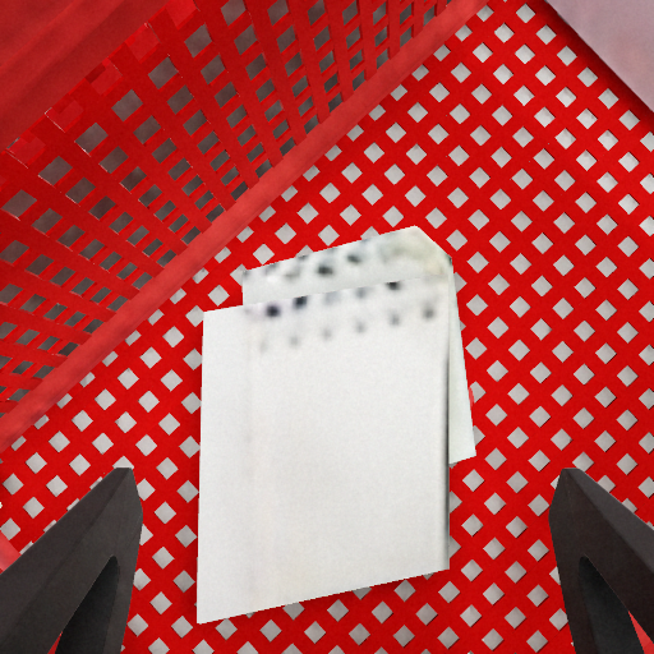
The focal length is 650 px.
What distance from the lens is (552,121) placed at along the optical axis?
0.572 feet

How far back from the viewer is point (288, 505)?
0.506ft

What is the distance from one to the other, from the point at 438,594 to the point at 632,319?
0.289 feet

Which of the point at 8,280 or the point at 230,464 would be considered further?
the point at 230,464

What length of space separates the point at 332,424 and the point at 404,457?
1.9 centimetres

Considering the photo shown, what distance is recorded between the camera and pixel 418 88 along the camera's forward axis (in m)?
0.175

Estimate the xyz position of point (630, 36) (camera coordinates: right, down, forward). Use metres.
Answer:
(0.076, -0.072, 0.161)

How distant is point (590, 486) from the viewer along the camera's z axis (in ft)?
0.353

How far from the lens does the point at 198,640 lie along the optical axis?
16.6 centimetres

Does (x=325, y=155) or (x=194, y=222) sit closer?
(x=194, y=222)

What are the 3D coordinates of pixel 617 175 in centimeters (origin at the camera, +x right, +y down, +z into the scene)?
(7.8, -4.1, 17.3)

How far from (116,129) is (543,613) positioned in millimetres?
152

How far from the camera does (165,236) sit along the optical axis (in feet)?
0.484

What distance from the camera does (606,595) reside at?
106 millimetres

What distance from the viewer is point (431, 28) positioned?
0.166 metres

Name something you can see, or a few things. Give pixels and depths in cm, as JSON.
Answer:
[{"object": "small notepad", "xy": [299, 418], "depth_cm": 15.6}, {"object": "red basket", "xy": [56, 37], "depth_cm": 8.9}]

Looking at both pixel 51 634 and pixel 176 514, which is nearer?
pixel 51 634

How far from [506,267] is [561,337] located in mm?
23
